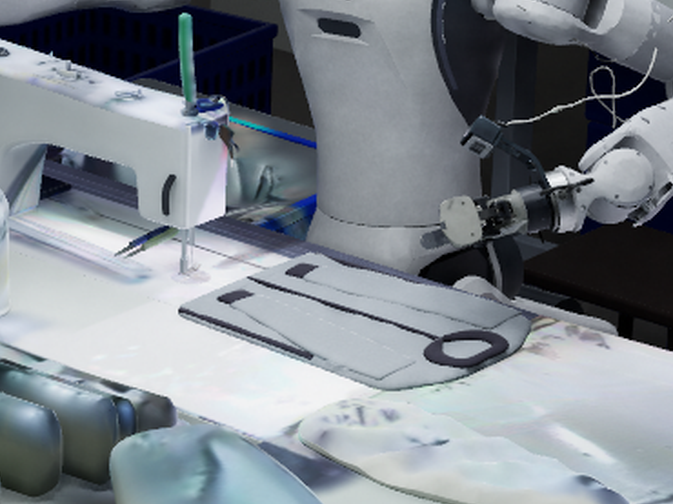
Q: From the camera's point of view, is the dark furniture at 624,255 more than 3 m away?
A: yes
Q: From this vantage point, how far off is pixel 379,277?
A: approx. 4.05 m
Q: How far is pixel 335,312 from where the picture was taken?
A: approx. 3.94 m
